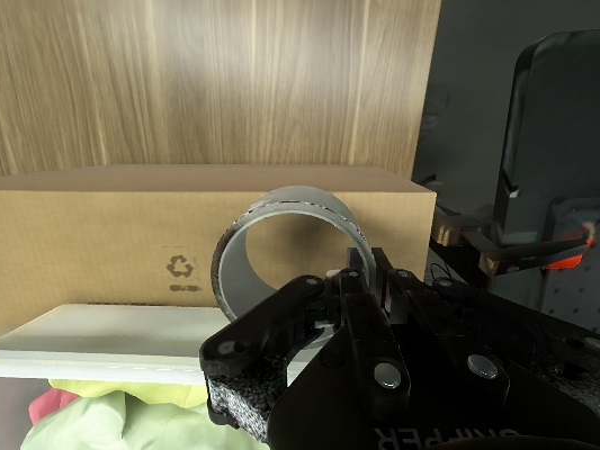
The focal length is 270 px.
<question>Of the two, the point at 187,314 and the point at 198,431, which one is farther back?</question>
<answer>point at 187,314</answer>
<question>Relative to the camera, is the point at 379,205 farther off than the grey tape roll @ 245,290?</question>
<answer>Yes.</answer>
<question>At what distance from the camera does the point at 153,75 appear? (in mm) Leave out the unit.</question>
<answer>451</answer>
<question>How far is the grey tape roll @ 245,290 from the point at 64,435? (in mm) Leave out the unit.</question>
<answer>154</answer>
